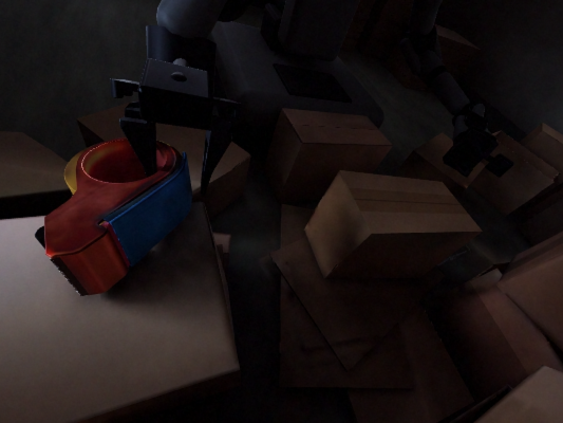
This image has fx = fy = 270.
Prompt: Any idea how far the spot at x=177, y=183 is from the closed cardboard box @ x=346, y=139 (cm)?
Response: Between the spot at x=177, y=183 and the closed cardboard box @ x=346, y=139, the distance is 44.3 centimetres.

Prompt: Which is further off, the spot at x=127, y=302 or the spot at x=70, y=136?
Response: From the camera's viewpoint, the farther of the spot at x=127, y=302 and the spot at x=70, y=136 is the spot at x=70, y=136.

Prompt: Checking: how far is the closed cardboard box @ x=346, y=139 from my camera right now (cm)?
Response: From the viewpoint of this photo, the closed cardboard box @ x=346, y=139 is 60.0 centimetres away.

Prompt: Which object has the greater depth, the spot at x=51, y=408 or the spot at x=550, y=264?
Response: Checking the spot at x=51, y=408 against the spot at x=550, y=264, the farther from the camera turns out to be the spot at x=550, y=264.

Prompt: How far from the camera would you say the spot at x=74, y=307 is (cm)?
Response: The z-distance from the camera to the spot at x=74, y=307 is 22.9 centimetres.

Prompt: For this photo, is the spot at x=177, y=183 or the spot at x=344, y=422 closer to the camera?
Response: Of the spot at x=177, y=183 and the spot at x=344, y=422, the lower depth value goes to the spot at x=177, y=183.

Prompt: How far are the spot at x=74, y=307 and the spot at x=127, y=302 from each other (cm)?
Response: The real-world distance between the spot at x=74, y=307 and the spot at x=127, y=302 is approximately 3.8 centimetres.

